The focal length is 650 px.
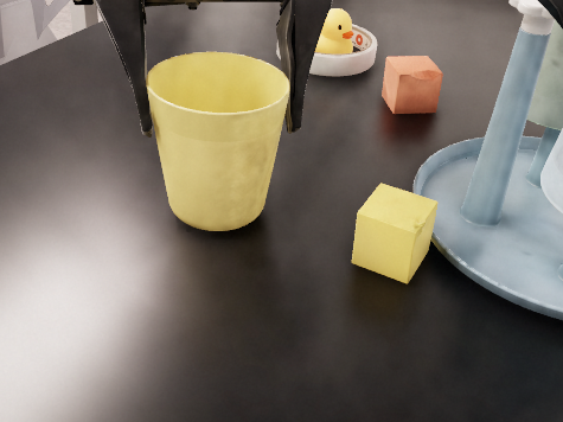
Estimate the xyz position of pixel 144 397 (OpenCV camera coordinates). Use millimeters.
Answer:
(-59, 80, 280)

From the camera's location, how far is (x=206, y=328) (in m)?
0.314

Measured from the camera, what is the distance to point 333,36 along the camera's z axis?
1.853 feet

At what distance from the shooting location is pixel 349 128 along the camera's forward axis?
484 mm

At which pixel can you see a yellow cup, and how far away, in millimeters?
(218, 180), 342 millimeters

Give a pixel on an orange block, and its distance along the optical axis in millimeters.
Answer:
(407, 95), 499 millimeters

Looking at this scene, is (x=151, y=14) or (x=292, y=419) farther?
(x=151, y=14)

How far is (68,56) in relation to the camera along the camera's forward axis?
55.9 cm

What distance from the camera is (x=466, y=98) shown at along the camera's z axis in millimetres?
537

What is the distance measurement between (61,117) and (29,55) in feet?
0.395

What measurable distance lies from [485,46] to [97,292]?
46.7 centimetres

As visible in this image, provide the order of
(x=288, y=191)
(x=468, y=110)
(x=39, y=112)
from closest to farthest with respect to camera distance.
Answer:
(x=288, y=191) < (x=39, y=112) < (x=468, y=110)

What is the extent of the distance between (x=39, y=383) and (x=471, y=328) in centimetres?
20.4

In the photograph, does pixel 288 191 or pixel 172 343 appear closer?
pixel 172 343

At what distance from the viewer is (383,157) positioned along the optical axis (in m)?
0.454

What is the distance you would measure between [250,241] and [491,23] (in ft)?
1.492

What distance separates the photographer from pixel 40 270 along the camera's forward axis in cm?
34.1

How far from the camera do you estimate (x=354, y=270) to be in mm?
355

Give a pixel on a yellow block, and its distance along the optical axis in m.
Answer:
(403, 223), 0.334 m

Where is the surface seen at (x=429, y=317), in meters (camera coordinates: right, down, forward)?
(0.075, 0.054, 0.329)
